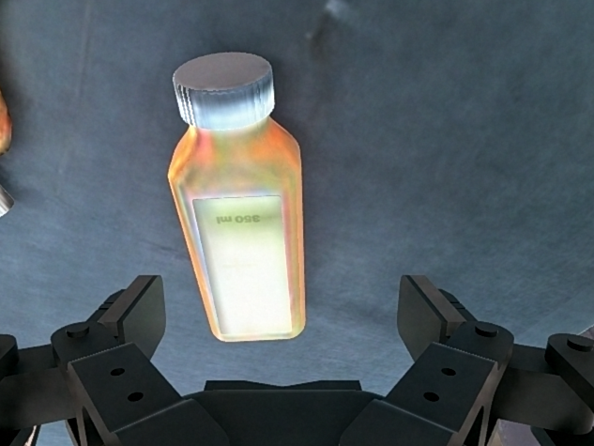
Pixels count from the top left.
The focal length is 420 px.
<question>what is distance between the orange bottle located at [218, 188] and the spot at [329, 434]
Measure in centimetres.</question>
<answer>13.5</answer>
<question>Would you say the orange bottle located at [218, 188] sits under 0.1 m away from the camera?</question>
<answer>No</answer>
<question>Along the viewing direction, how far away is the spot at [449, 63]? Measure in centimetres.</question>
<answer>20.1</answer>
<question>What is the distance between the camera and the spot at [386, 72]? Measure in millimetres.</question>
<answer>202</answer>
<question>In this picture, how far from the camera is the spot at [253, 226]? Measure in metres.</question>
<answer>0.203</answer>
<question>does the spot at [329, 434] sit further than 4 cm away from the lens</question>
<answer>Yes</answer>
